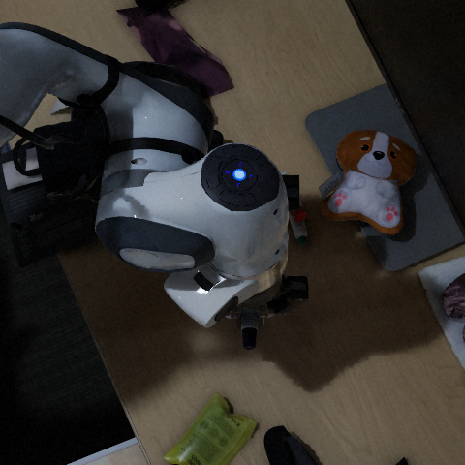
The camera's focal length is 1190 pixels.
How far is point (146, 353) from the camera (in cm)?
141.3
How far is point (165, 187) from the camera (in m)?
1.083
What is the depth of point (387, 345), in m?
1.438
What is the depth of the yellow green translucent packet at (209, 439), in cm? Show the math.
Physical size ≈ 6.2 cm
Endpoints: (191, 425), (233, 459)
Size in pixels = √((233 - 191)² + (459 - 425)²) = 54 px
Depth = focal length × physical size / size in pixels = 1190 × 6.2 / 54 = 136.6 cm
